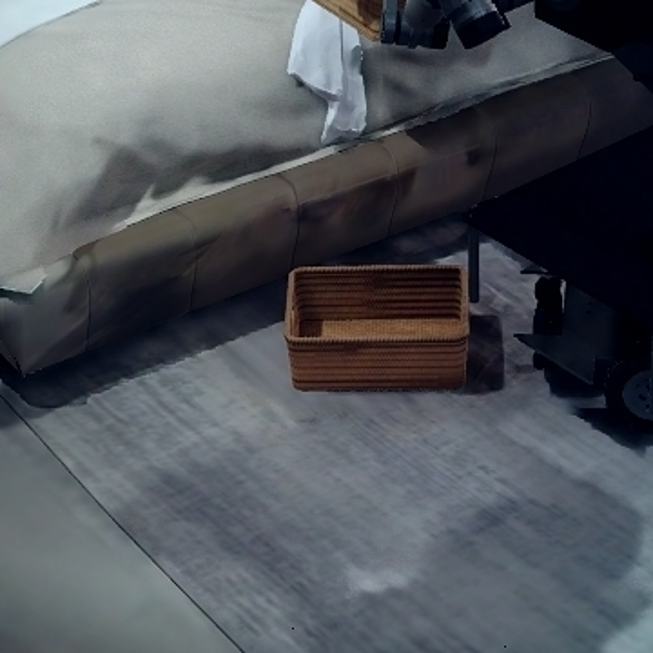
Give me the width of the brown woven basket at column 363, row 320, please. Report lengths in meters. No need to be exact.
0.3
